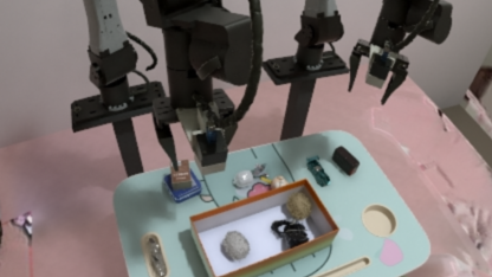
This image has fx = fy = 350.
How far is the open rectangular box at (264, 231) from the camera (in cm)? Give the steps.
True size ≈ 14.0 cm
Endpoints: (251, 196), (279, 267)
Apparent size = √((279 - 251)² + (267 - 196)²) = 76 px
Distance = focal length × true size / apparent size = 350 × 14.0 / 76 = 64.5 cm
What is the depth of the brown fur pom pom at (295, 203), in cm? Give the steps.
True size ≈ 5.6 cm
Endpoints: (288, 196), (308, 216)
Apparent size = √((308 - 288)² + (216 - 196)²) = 28 px
Distance = focal length × true size / apparent size = 350 × 5.6 / 28 = 70.0 cm
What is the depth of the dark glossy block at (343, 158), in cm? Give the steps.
True size ≈ 6.7 cm
Endpoints: (334, 149), (355, 170)
Apparent size = √((355 - 334)² + (170 - 149)²) = 30 px
Distance = focal length × true size / apparent size = 350 × 6.7 / 30 = 78.2 cm
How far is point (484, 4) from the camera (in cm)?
145.6
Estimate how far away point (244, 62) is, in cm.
35.4
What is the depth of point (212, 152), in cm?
37.5
